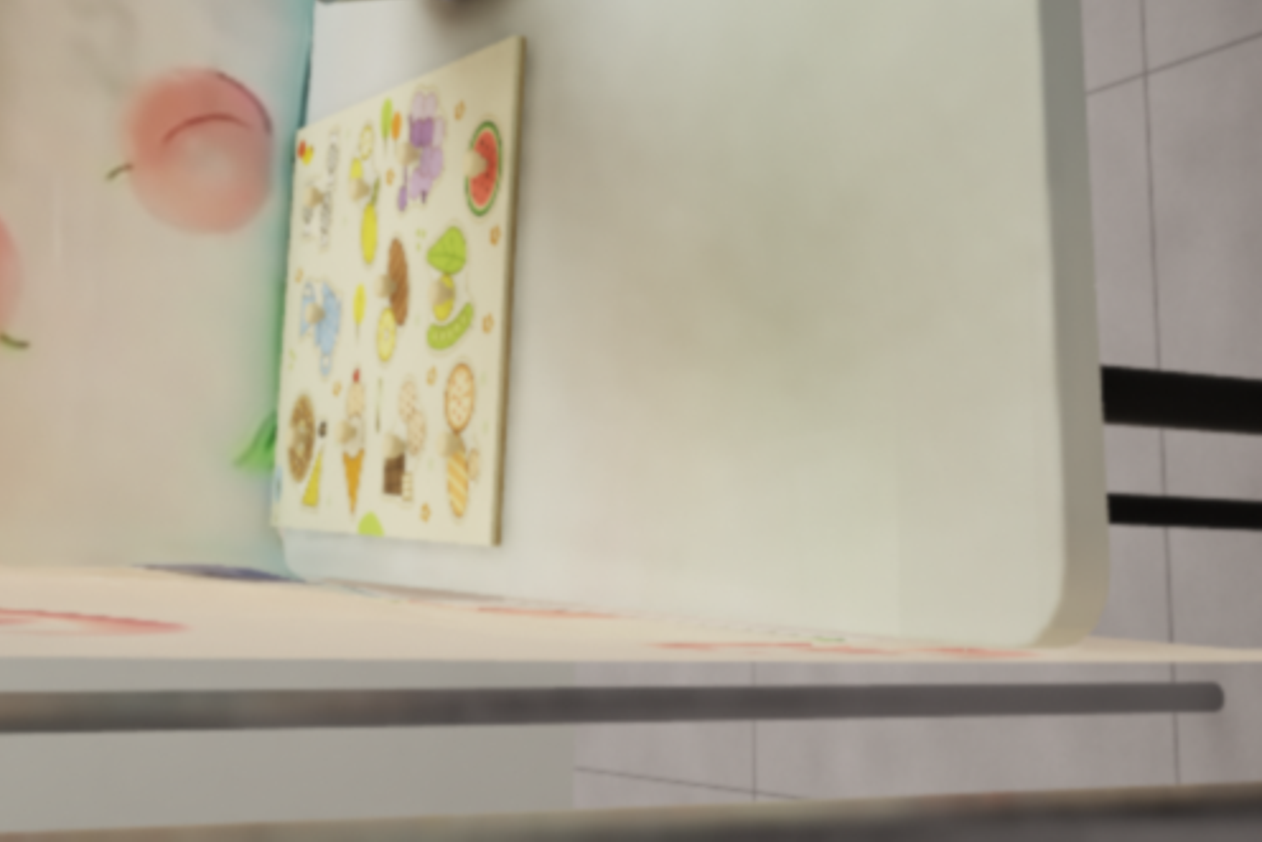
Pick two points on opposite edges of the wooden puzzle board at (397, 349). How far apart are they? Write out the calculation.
True size ≈ 22.0 cm
Endpoints: (385, 536), (415, 79)
Apparent size = √((415 - 385)² + (536 - 79)²) = 458 px
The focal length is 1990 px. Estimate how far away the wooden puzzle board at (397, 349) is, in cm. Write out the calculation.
Distance from the camera = focal length × true size / apparent size = 1990 × 22.0 / 458 = 95.6 cm
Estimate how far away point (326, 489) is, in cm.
101.7
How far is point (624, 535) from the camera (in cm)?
74.6
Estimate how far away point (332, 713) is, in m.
1.132
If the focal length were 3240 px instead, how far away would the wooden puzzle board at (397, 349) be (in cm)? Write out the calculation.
Distance from the camera = focal length × true size / apparent size = 3240 × 22.0 / 458 = 155.6 cm
